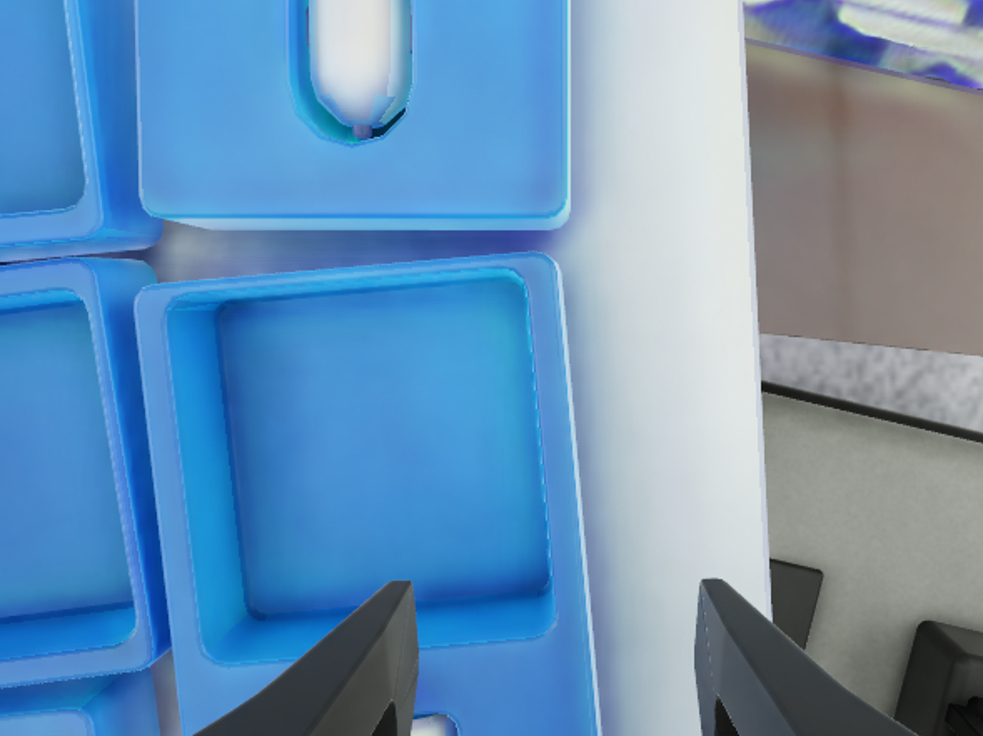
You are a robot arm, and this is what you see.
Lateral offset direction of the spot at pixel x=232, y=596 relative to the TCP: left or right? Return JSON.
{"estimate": "left"}
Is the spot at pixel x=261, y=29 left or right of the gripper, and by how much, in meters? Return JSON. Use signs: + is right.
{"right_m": -0.054}
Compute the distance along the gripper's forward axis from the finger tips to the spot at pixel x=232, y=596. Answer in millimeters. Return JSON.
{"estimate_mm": 54}
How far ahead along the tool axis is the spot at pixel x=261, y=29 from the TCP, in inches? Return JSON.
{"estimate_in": 3.1}
